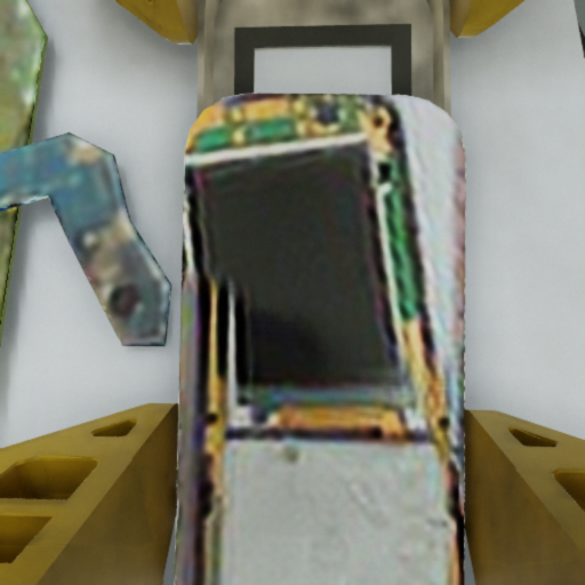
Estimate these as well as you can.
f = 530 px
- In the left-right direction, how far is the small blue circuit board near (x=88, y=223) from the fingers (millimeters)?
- left 46 mm
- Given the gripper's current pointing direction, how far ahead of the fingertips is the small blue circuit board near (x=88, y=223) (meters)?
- 0.028 m
